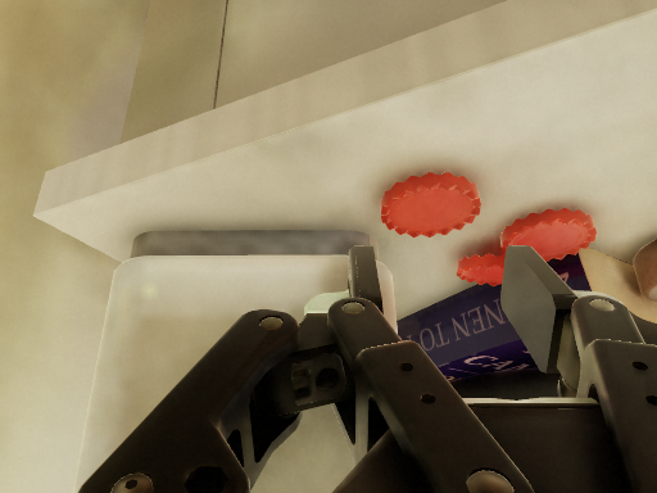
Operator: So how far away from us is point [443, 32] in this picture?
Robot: 0.135 meters
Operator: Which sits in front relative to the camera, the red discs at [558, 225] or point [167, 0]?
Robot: the red discs at [558, 225]
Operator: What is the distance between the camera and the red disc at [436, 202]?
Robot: 0.168 meters
